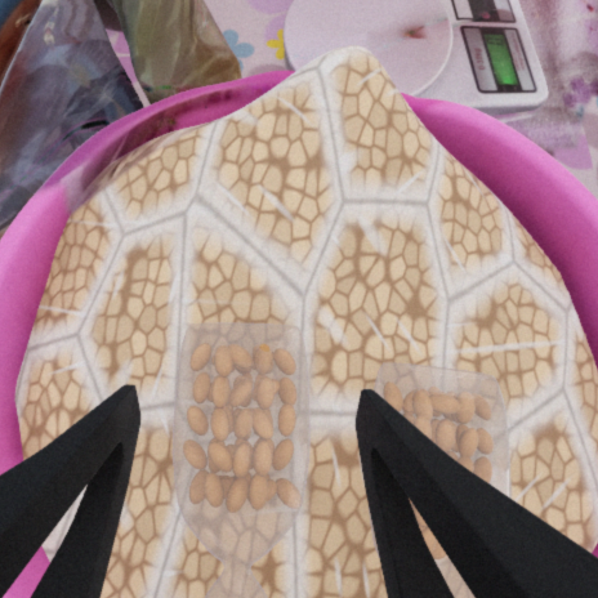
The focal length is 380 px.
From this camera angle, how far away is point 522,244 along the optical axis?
22.3 centimetres

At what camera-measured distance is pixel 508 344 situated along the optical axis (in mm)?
206

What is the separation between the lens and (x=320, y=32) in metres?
0.322

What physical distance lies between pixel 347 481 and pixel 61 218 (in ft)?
0.644

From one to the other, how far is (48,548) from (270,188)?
0.672 feet

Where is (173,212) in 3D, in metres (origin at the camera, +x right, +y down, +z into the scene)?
(-0.066, -0.045, 0.183)

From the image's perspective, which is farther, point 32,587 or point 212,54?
point 212,54

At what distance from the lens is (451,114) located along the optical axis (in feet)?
0.724

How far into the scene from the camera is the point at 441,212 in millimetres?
202

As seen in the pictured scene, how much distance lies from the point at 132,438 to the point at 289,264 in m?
0.108

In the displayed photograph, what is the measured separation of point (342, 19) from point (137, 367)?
1.095 ft

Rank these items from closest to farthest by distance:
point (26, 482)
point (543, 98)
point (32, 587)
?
point (26, 482) < point (32, 587) < point (543, 98)

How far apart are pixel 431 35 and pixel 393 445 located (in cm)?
36.7

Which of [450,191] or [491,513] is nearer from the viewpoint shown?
[491,513]

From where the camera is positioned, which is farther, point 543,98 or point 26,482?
point 543,98

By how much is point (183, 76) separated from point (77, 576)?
0.976 feet

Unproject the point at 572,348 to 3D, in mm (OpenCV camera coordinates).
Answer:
(135, 24, 219)

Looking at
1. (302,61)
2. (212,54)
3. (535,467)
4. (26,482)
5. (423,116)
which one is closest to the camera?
(26,482)

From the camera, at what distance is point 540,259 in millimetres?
227

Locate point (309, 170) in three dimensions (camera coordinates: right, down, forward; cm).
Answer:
(0.2, -6.2, 18.1)

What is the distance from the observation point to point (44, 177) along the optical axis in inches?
10.00

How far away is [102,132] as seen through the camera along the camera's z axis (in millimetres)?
188

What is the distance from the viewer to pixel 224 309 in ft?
0.592
